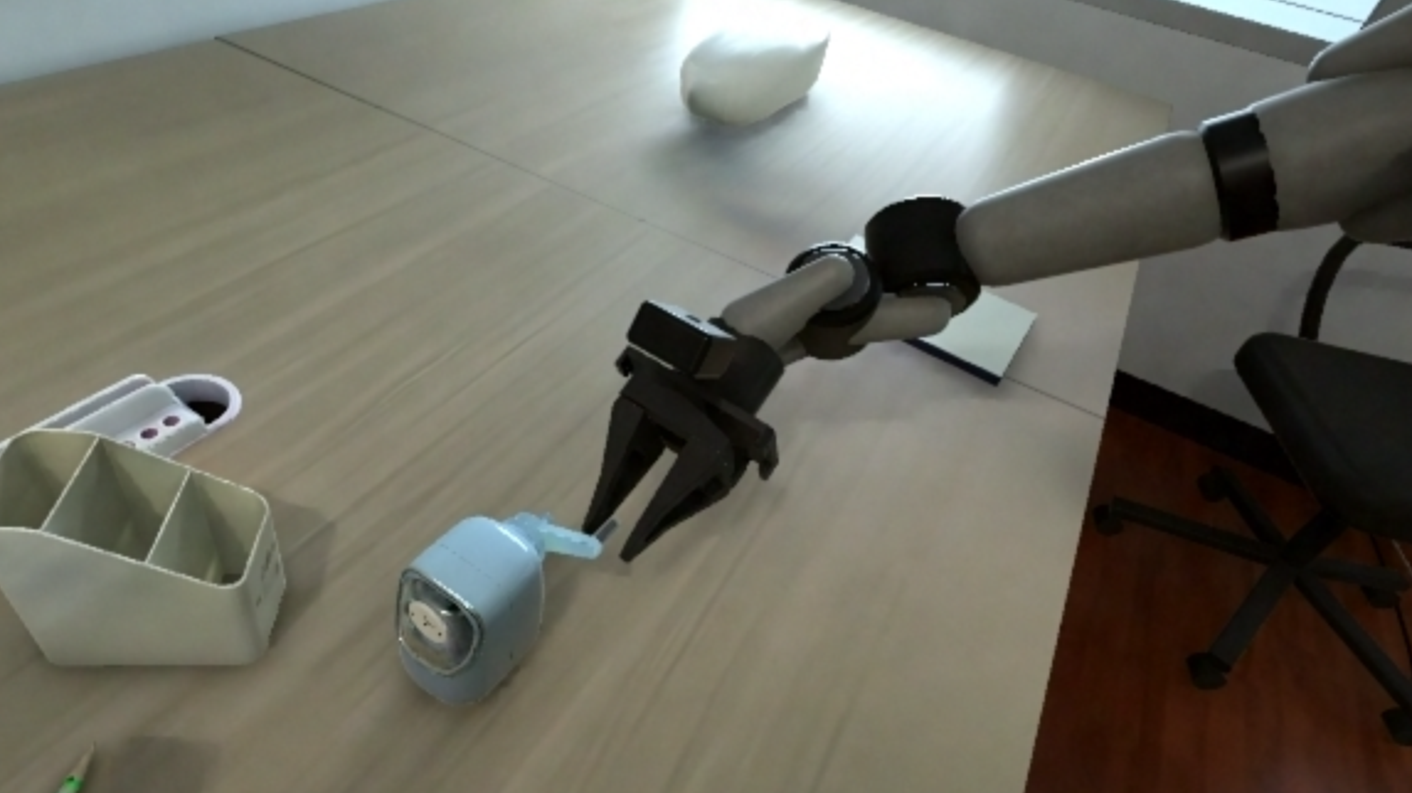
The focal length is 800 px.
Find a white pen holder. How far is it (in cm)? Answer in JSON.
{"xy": [75, 567], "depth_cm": 37.9}
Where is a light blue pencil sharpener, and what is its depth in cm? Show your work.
Pixel: (449, 646)
Edges: (413, 679), (536, 517)
Apparent size = √((536 − 413)² + (679 − 517)²) = 203 px
Real size ≈ 10.7 cm
Depth = focal length × real size ÷ apparent size = 800 × 10.7 ÷ 203 = 42.2 cm
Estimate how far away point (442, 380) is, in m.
0.65
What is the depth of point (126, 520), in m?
0.44
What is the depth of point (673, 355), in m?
0.38
